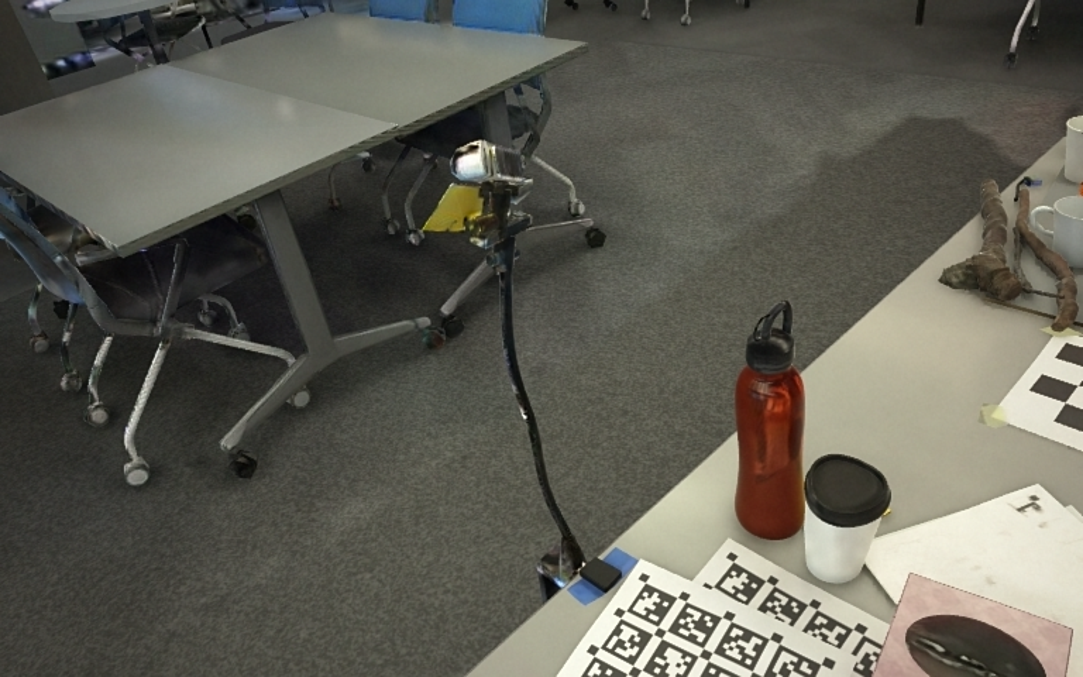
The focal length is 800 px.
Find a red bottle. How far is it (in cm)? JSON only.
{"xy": [783, 504], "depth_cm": 80.8}
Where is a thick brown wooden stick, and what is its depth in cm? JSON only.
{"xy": [999, 281], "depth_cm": 110.1}
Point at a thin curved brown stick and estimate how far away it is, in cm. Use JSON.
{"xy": [1065, 310], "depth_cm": 104.7}
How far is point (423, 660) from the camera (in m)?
1.624
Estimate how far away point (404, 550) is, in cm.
187.2
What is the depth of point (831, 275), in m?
2.584
